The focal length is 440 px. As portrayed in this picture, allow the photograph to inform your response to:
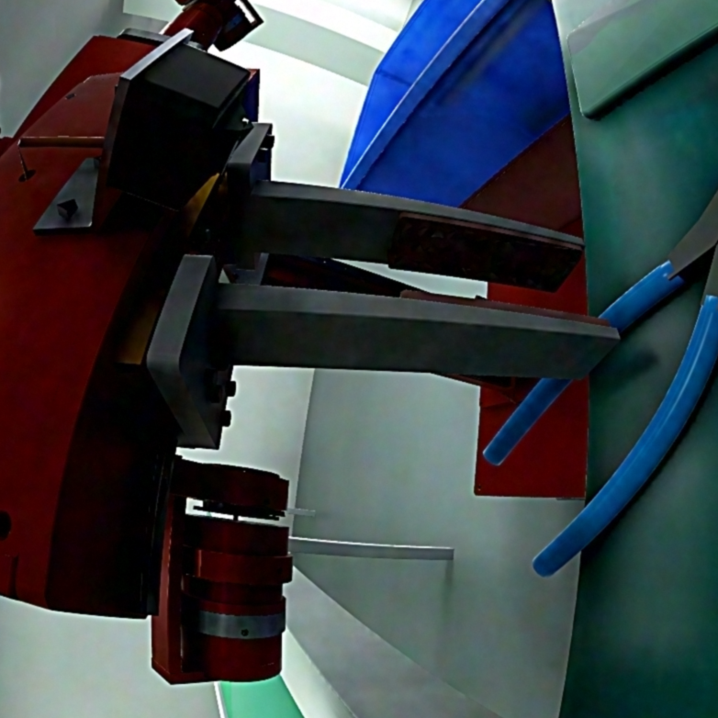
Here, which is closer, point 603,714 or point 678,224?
point 603,714

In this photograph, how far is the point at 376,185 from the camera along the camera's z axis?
2.574ft

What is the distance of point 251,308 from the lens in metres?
0.086

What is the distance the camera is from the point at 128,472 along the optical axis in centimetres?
7.6

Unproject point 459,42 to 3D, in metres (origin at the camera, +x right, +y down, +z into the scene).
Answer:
(0.109, -0.415, 0.459)

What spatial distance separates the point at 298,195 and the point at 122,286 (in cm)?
5.3

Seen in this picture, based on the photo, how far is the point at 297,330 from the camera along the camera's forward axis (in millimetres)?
91

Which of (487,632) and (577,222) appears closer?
(577,222)

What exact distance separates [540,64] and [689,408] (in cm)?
58.9

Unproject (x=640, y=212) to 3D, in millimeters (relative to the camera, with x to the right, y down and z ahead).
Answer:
(94, -52, 122)

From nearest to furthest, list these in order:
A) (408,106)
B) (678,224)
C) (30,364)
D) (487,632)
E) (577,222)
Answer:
(30,364), (678,224), (408,106), (577,222), (487,632)

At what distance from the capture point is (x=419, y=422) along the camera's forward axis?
1.788 m

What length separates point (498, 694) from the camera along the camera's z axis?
944 millimetres

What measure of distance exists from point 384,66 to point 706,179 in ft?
3.609

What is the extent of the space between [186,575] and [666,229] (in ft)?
0.900

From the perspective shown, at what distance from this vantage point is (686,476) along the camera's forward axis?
8.8 cm

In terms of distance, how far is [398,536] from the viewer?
1.715m

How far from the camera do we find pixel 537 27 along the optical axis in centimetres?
41.6

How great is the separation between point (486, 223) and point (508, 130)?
62.1 centimetres

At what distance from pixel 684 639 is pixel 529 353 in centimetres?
8.7

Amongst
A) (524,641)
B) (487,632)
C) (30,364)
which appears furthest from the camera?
(487,632)

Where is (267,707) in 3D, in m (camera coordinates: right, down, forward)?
(-0.145, 0.448, 0.442)
